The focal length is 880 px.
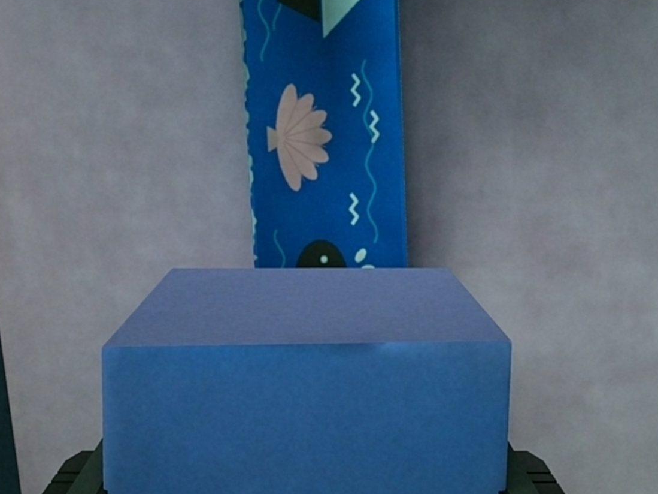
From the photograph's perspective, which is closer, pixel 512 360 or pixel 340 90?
pixel 340 90

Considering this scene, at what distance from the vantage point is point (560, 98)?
299mm

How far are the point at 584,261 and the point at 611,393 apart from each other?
0.050 metres

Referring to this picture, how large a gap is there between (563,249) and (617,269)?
0.067 ft

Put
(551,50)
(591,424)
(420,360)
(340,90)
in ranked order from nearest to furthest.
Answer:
1. (420,360)
2. (340,90)
3. (551,50)
4. (591,424)

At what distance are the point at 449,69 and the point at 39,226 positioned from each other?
152 millimetres

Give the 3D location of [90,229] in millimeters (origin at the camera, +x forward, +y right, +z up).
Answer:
(304, -83, 6)

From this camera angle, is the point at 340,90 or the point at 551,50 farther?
the point at 551,50

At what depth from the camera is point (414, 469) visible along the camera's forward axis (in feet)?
0.482

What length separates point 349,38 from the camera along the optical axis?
243 mm

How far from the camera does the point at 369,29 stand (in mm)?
243

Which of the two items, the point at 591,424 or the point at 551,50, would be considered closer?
the point at 551,50

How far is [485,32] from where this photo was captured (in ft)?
0.970

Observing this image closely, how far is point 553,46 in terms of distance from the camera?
297mm

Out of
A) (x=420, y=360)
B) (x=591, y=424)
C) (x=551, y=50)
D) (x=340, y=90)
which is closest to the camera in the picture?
(x=420, y=360)

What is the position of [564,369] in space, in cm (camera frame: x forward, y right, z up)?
(31.4, 8.4, -4.4)

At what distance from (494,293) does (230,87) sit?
11.6 cm

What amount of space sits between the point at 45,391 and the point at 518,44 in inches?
8.09

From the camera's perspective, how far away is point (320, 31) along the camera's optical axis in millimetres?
243

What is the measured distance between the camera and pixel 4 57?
0.295m

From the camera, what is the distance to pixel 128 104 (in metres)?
0.298

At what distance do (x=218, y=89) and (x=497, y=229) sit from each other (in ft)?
0.353

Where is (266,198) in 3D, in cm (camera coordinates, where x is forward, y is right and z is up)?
(25.0, -1.8, 1.4)
